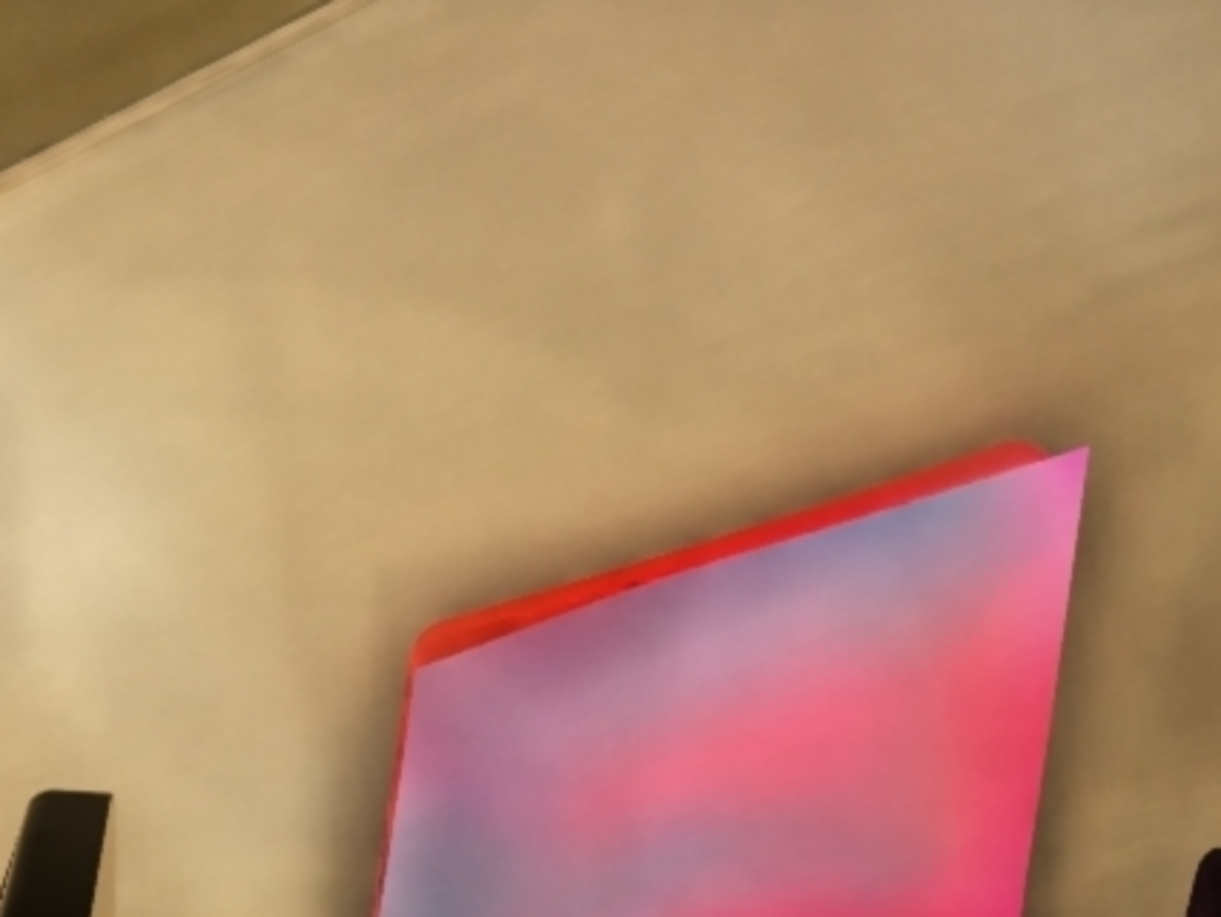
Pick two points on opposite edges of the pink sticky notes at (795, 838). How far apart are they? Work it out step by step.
Physical size: about 6.0 cm
Endpoints: (390, 788), (1028, 867)
Size in the image = sqrt((1028 - 390)^2 + (867 - 788)^2) = 643 px
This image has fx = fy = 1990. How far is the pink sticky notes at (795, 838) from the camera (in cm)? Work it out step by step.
Distance from the camera = focal length * physical size / size in the image = 1990 * 6.0 / 643 = 18.6 cm
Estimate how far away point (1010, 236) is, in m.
0.17
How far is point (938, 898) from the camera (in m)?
0.19
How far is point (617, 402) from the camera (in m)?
0.18
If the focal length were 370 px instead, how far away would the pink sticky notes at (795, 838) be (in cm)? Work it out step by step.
Distance from the camera = focal length * physical size / size in the image = 370 * 6.0 / 643 = 3.5 cm
